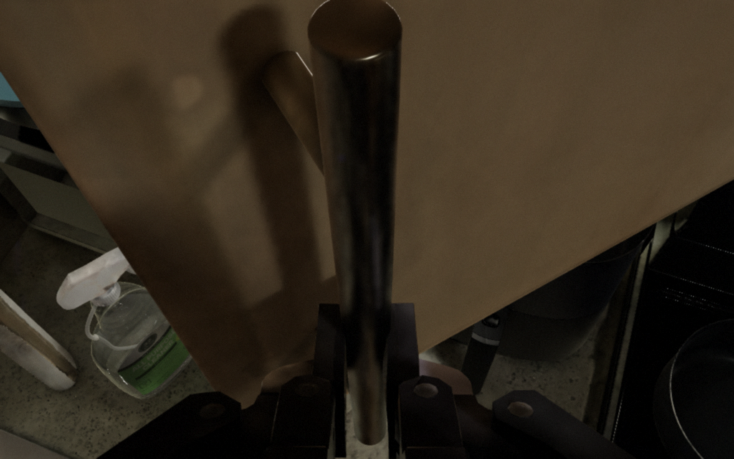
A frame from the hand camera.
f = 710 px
Pick the nearer of point [528, 332] and point [391, 448]. Tell me briefly.
Should be point [391, 448].
Can you tell how far the paper towel roll seen at [27, 338] is from the camera? Tell me briefly.
About 80.5 cm from the camera.
Say how much deeper point [267, 287] sits than point [151, 118]. Tell me briefly.
By about 7.4 cm.
Farther one, point [704, 244] or point [525, 6]? Tell me briefly.
Point [704, 244].
